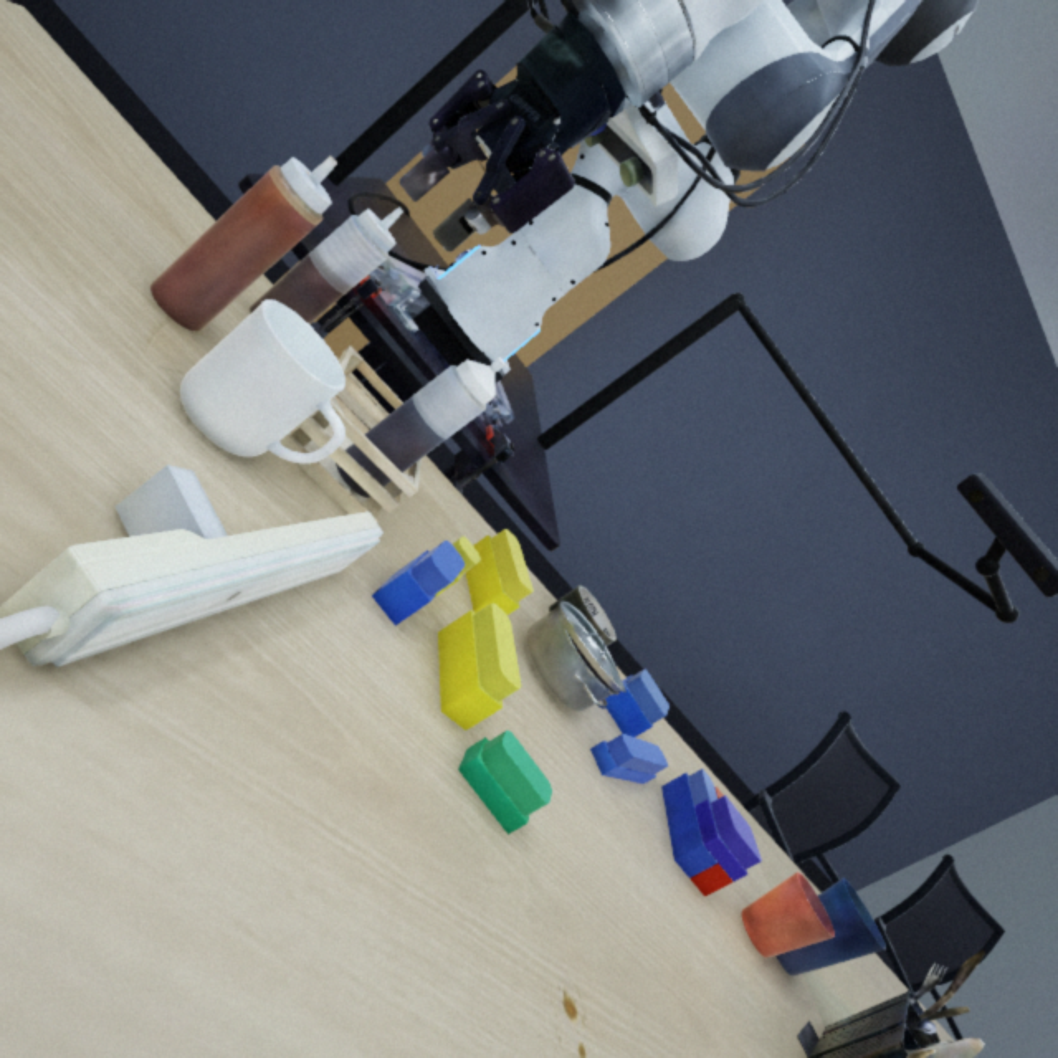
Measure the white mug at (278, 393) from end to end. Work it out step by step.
Physical span ≈ 11.0 cm
Edge pixels: (221, 447), (328, 348)
Span in pixels = √((328 - 221)² + (447 - 348)²) = 146 px
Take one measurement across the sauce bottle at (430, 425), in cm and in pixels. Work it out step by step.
Physical span ≈ 4.7 cm
Edge pixels: (409, 398), (442, 441)
Span in pixels = √((442 - 409)² + (441 - 398)²) = 54 px
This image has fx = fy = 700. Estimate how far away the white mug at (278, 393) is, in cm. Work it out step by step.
Depth = focal length · physical span / span in pixels = 700 · 11.0 / 146 = 52.7 cm
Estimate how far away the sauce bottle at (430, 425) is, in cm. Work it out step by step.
Depth = focal length · physical span / span in pixels = 700 · 4.7 / 54 = 60.9 cm
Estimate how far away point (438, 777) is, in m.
0.491
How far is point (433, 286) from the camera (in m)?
0.974
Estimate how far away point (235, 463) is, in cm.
50.8
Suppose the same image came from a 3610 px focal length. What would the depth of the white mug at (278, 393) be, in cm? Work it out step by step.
Depth = focal length · physical span / span in pixels = 3610 · 11.0 / 146 = 272.0 cm
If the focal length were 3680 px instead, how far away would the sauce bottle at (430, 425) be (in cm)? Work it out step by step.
Depth = focal length · physical span / span in pixels = 3680 · 4.7 / 54 = 320.3 cm
